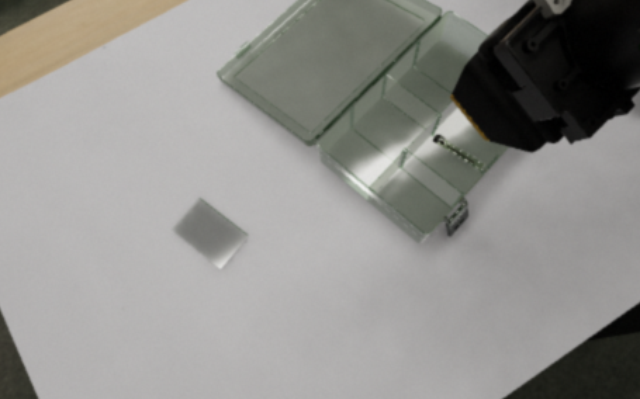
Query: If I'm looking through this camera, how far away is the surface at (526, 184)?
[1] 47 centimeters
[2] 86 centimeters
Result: 1
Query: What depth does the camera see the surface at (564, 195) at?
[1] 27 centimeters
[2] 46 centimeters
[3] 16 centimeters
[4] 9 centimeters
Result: 2
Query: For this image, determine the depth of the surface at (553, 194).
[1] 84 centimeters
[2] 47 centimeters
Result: 2
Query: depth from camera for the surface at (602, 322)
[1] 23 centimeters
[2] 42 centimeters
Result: 2
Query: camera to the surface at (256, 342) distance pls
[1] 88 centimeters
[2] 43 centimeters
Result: 2
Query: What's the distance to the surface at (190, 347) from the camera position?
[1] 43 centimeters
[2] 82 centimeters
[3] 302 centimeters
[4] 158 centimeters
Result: 1
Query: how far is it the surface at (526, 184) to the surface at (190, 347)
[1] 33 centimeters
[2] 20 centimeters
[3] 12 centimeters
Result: 1
